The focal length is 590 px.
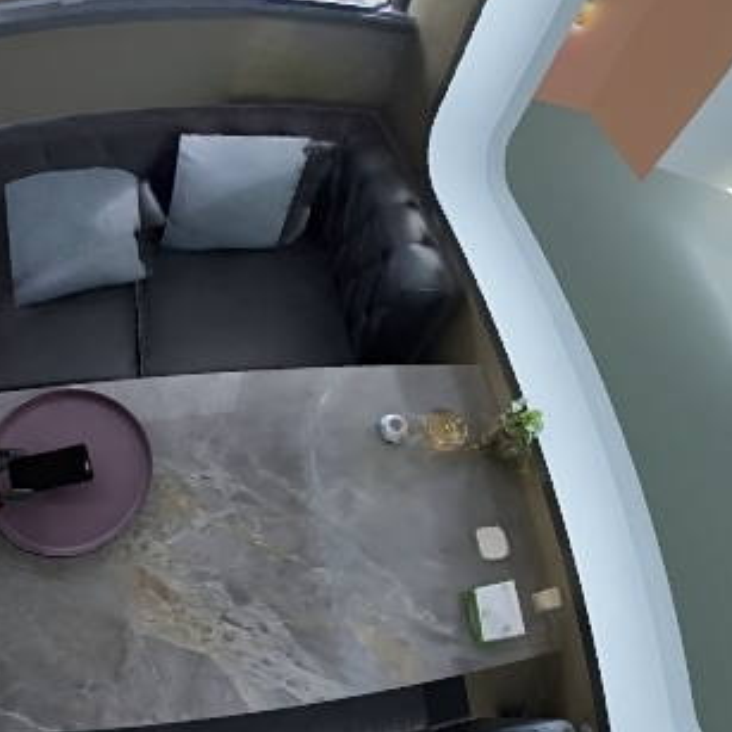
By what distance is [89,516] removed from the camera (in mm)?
983

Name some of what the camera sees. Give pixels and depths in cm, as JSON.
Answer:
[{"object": "pale blue cushion", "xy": [215, 199], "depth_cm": 161.5}, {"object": "tissue box", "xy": [487, 625], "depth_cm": 108.8}, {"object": "black phone", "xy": [46, 470], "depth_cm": 96.5}]

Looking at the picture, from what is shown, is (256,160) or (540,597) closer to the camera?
(540,597)

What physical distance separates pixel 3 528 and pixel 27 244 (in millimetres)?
905

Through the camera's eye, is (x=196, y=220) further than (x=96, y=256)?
Yes

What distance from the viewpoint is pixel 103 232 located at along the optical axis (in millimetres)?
1557

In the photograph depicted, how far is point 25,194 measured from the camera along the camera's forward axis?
146.4cm

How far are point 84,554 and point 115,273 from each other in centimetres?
92.6

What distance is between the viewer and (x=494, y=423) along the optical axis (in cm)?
131.4

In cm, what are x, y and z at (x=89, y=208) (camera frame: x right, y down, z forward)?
(-75.4, -48.4, 153.3)

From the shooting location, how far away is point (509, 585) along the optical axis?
1.148 m

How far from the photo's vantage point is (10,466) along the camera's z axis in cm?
94.6

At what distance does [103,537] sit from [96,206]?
1.014 meters

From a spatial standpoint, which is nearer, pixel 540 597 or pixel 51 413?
pixel 51 413

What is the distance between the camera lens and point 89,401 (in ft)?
3.618

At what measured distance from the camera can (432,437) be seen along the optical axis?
1274 mm

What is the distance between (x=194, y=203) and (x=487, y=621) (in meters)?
1.323

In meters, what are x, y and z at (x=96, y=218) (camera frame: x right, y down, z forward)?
(-0.736, -0.454, 1.544)
